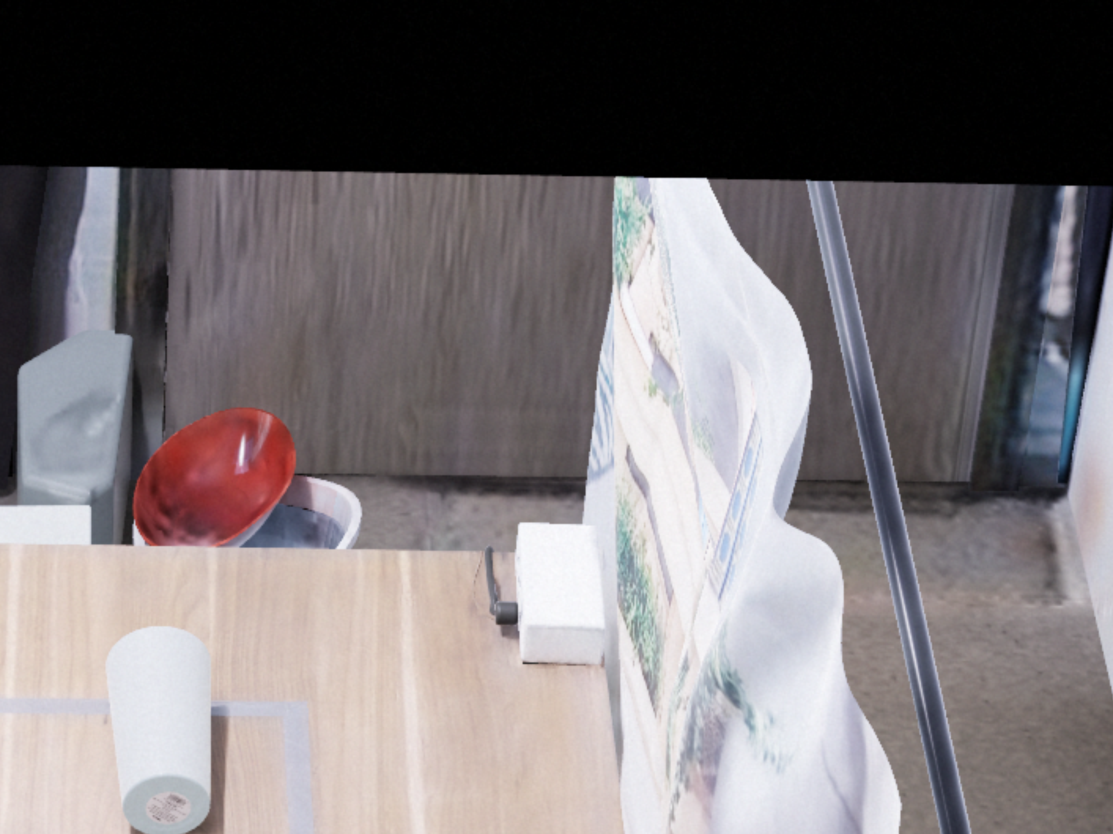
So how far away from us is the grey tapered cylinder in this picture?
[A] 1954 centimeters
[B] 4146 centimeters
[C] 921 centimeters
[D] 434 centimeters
D

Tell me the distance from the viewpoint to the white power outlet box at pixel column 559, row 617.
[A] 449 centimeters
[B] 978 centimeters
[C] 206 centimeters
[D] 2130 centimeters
A

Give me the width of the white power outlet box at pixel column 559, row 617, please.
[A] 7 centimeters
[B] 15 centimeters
A

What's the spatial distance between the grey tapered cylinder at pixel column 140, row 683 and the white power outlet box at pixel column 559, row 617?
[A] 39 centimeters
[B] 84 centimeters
A

